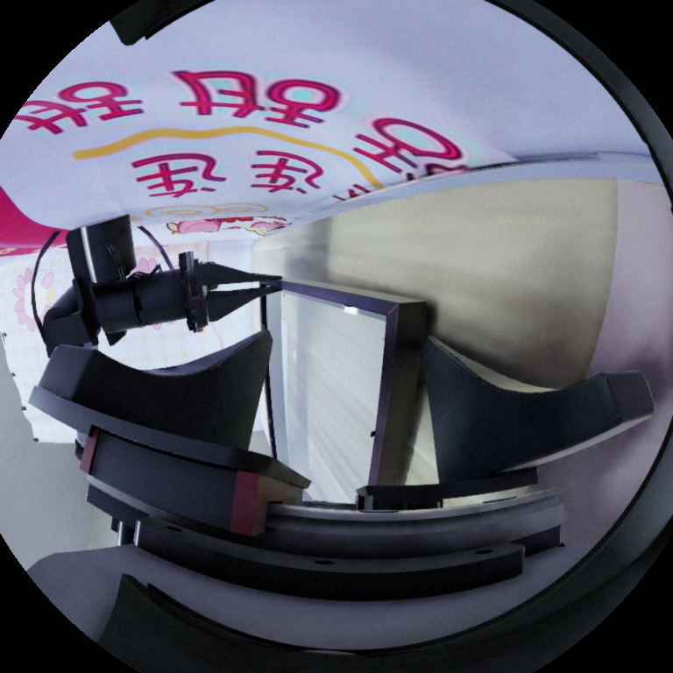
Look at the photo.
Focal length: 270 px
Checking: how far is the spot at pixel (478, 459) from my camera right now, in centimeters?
around 7.7 centimeters

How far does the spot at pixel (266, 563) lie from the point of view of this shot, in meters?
around 0.020 meters

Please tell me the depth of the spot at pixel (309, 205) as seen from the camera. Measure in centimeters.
around 25.2 centimeters

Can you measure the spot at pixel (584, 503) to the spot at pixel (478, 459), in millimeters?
around 59 millimeters

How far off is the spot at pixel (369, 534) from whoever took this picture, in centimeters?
around 2.7 centimeters

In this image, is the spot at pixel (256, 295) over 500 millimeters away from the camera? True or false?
false

